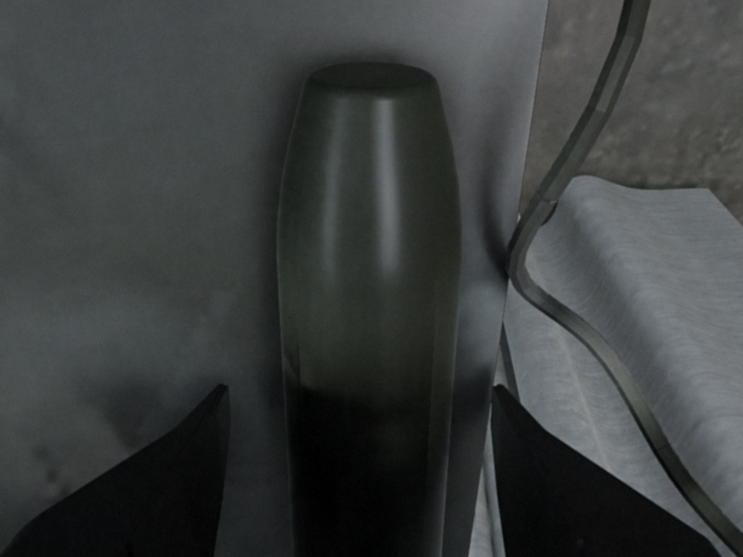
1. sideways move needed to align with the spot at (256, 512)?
Looks like 31mm left.
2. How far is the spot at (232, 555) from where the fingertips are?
76mm in a straight line.
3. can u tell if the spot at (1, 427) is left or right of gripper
I'd say left.
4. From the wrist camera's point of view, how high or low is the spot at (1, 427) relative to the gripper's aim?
A correction of 12mm down.
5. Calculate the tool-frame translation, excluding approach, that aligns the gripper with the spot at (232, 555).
Shift 40mm left and 60mm down.
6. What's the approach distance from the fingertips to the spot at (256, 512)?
Around 19mm forward.
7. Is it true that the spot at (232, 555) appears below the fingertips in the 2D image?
Yes.
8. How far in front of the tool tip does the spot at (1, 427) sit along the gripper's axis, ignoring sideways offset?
The spot at (1, 427) is 12mm ahead.
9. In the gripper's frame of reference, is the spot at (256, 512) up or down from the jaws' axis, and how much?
That's 42mm down, gripper frame.
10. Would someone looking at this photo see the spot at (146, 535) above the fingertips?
No.
